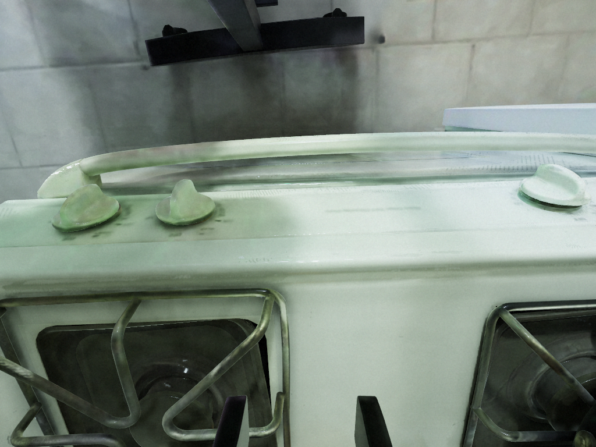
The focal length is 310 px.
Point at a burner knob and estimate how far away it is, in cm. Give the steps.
Pixel: (567, 191)
Edges: (551, 211), (559, 165)
Size in the image = √((559 − 551)² + (211 − 165)²) = 47 px
Real size ≈ 4.2 cm
Distance = focal length × real size / size in the image = 310 × 4.2 / 47 = 27.7 cm
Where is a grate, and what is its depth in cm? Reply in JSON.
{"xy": [30, 379], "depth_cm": 21.5}
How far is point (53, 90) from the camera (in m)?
1.020
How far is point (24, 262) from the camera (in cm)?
23.6
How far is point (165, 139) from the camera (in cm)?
107.9
